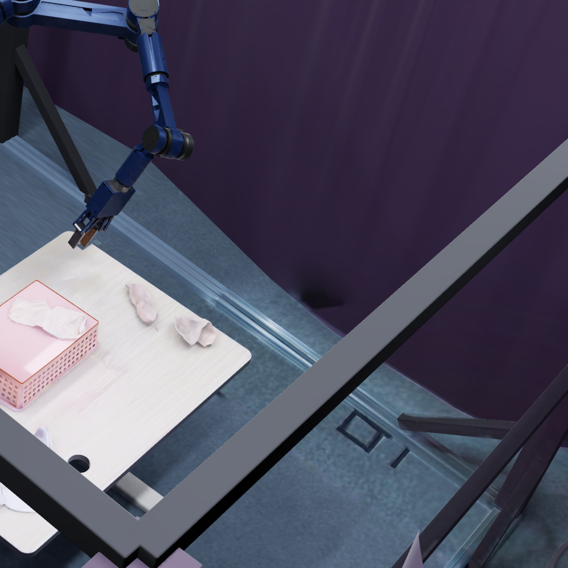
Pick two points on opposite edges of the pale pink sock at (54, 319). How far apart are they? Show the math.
Actual size ≈ 18.1 cm
Edge pixels: (12, 303), (84, 330)
Size in pixels = √((84 - 12)² + (330 - 303)²) = 77 px
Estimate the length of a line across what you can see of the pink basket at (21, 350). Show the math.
Actual size ≈ 21.9 cm
Edge pixels: (1, 304), (62, 377)
Size in pixels = √((62 - 1)² + (377 - 304)²) = 95 px
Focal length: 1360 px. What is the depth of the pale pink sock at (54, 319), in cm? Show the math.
Distance = focal length × actual size / size in pixels = 1360 × 18.1 / 77 = 319.7 cm
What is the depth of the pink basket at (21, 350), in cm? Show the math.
Distance = focal length × actual size / size in pixels = 1360 × 21.9 / 95 = 313.5 cm
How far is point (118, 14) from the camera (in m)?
3.210
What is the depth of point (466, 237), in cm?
164.0
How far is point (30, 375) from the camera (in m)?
2.983
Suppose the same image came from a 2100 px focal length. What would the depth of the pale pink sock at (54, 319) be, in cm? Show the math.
Distance = focal length × actual size / size in pixels = 2100 × 18.1 / 77 = 493.6 cm
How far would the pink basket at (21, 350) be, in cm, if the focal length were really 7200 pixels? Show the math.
Distance = focal length × actual size / size in pixels = 7200 × 21.9 / 95 = 1659.8 cm
